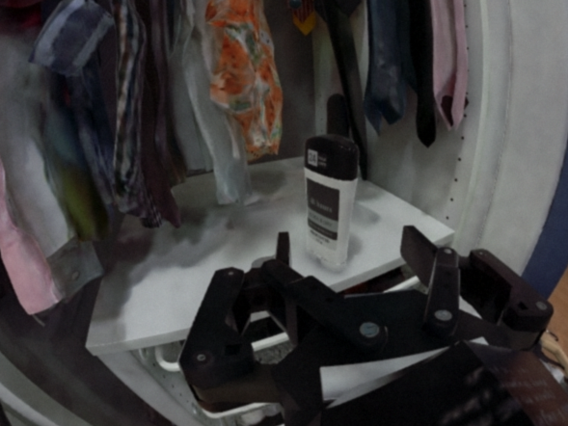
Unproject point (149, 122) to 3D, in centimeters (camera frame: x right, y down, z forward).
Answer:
(-14.0, -9.4, 23.0)

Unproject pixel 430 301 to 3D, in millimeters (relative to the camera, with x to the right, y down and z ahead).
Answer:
(50, 30, 73)

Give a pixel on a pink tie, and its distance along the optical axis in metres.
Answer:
(456, 85), 0.207 metres

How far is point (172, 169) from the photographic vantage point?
28.1 centimetres

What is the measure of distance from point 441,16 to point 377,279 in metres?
0.37

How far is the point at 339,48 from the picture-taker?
0.38m

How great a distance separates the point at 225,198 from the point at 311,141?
146 mm

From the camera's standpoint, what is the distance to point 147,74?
28.2cm

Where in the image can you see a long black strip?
(333, 13)

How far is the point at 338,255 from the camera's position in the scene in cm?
26.4

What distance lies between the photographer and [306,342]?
0.07 metres

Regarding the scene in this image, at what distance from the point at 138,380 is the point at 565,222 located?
0.56 m

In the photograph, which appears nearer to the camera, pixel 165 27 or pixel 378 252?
pixel 165 27

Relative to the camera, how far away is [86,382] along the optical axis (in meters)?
0.33

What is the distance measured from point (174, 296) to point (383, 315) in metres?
0.24

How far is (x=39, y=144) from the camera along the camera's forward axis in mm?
152

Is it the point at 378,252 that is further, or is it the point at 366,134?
the point at 366,134

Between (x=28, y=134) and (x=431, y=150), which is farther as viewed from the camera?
(x=431, y=150)

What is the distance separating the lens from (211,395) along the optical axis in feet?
0.20

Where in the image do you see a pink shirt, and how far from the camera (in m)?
(33, 298), 0.116 m

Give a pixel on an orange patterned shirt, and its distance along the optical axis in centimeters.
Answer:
(244, 77), 27.2 centimeters
